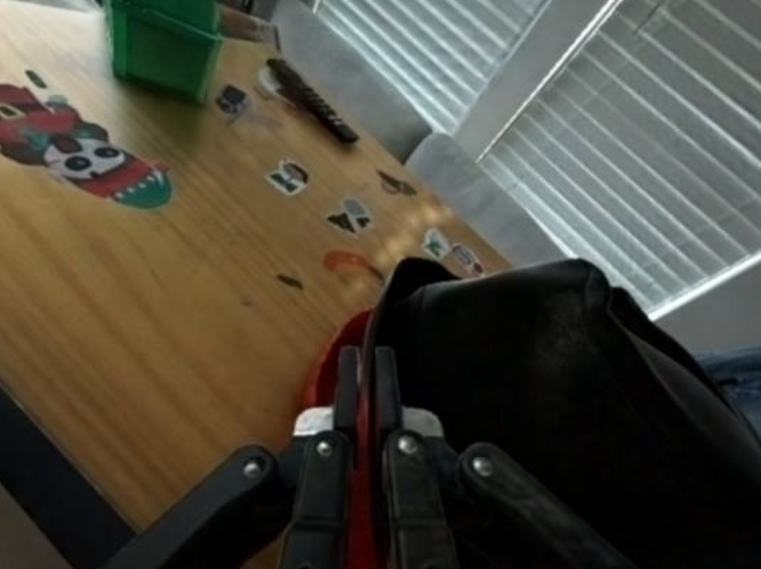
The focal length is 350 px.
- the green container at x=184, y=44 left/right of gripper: left
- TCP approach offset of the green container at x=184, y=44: 29.0 centimeters
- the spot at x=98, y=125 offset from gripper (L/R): 20.4 centimeters to the left
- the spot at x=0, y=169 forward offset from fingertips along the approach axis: 12.1 centimeters
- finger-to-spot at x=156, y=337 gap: 13.3 centimeters
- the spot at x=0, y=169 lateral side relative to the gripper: left
